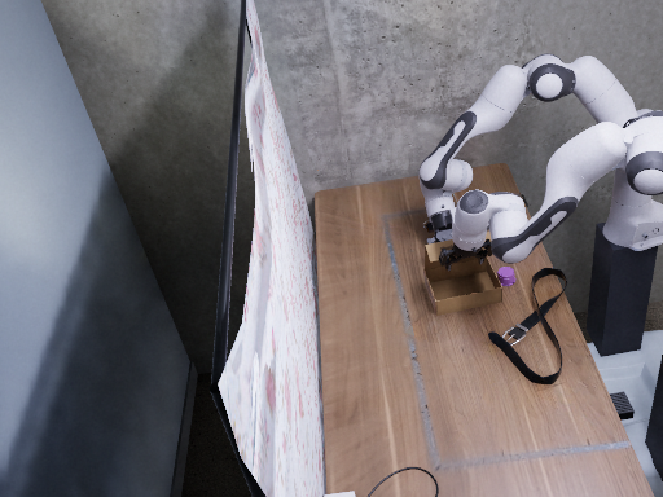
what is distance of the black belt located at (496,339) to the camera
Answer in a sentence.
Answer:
The camera is separated from the black belt located at (496,339) by 1.97 m.
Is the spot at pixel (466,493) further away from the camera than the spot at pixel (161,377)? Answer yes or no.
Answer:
No
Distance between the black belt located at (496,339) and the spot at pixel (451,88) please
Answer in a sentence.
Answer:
Measured point to point, the black belt located at (496,339) and the spot at pixel (451,88) are 0.95 m apart.
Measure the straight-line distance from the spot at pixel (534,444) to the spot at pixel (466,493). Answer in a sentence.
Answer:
The direct distance between the spot at pixel (534,444) and the spot at pixel (466,493) works out to 0.21 m.
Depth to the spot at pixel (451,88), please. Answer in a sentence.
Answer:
The spot at pixel (451,88) sits 2.47 m from the camera.
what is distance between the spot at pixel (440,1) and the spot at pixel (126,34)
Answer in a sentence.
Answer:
The estimated distance from the spot at pixel (126,34) to the spot at pixel (440,1) is 1.00 m.
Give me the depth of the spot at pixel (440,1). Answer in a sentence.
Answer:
The distance between the camera and the spot at pixel (440,1) comes out to 2.28 m.
